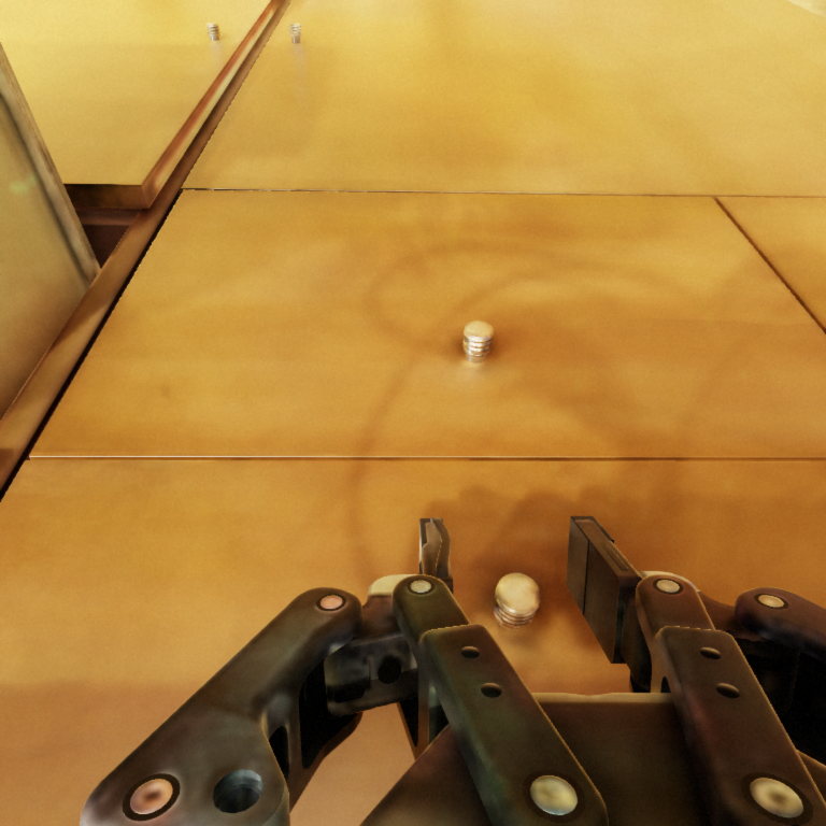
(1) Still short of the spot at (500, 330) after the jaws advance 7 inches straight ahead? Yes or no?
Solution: No.
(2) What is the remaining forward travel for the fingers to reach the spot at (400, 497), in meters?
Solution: ~0.040 meters.
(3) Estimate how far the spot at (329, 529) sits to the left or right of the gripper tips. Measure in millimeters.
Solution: Left by 55 millimeters.
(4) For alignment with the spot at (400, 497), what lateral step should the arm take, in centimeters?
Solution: Left by 3.1 centimeters.
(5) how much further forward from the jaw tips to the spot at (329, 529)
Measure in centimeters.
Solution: ~2.9 centimeters.
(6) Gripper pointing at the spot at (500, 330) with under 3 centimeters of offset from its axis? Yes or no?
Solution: No.
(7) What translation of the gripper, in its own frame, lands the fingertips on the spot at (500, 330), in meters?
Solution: Right by 0.017 meters / up by 0.056 meters / forward by 0.122 meters.
